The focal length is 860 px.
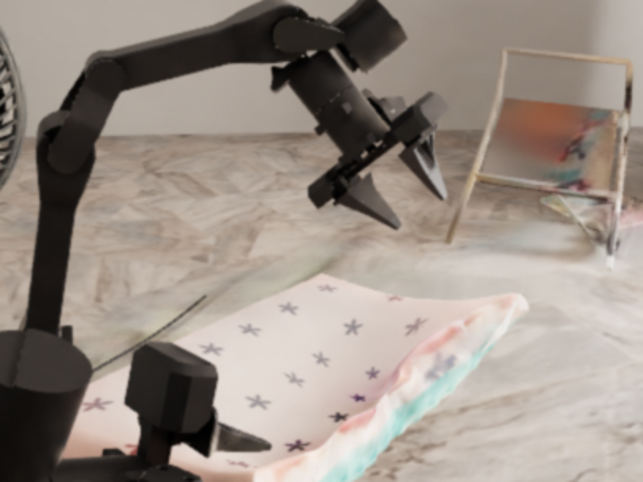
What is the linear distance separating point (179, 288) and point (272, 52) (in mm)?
1342

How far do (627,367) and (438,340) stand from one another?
1.23 m

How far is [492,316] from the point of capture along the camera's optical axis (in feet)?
2.71

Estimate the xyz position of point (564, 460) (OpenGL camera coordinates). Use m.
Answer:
(0.442, -0.399, -1.541)

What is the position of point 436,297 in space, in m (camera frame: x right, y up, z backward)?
(0.288, -0.142, -2.135)

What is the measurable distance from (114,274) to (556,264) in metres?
1.18

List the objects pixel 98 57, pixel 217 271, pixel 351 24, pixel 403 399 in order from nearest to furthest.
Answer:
pixel 403 399 → pixel 98 57 → pixel 351 24 → pixel 217 271

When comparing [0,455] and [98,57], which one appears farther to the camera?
[98,57]

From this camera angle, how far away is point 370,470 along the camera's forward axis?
1.50m

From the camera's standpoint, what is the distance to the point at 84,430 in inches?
24.76

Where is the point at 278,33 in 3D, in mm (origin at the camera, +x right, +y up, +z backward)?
(-43, 207, -867)

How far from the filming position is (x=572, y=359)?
1.87 m

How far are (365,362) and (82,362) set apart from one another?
0.40 meters

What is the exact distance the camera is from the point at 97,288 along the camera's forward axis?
2.14m

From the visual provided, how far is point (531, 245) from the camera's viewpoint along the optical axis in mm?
2458

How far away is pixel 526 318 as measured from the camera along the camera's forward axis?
6.712 ft

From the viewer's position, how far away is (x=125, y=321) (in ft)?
6.51

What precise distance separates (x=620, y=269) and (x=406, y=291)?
0.62 m

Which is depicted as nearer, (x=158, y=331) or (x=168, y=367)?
(x=168, y=367)

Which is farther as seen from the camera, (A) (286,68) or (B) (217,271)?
(B) (217,271)

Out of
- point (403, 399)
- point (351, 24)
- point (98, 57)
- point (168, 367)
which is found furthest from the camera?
point (351, 24)

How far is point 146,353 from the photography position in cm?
51.2

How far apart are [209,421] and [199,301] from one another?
1.59 metres
